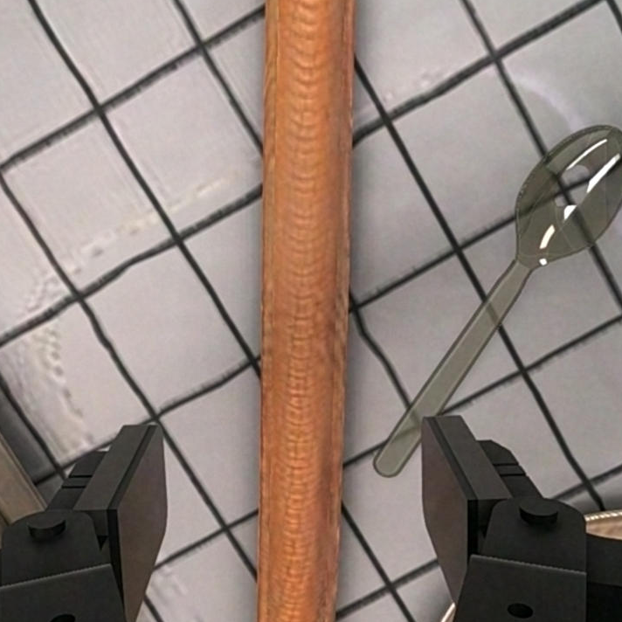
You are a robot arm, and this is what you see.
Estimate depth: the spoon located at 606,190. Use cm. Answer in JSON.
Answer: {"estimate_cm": 25.3}
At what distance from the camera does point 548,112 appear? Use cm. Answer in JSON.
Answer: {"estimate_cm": 24.9}
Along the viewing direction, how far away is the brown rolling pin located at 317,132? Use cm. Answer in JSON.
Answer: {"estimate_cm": 22.3}
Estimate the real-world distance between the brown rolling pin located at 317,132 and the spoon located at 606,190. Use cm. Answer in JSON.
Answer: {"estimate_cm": 9.6}
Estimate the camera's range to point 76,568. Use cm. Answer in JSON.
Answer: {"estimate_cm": 9.9}
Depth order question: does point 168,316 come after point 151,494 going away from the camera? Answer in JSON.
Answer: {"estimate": true}
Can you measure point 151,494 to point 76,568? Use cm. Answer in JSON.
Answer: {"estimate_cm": 4.2}
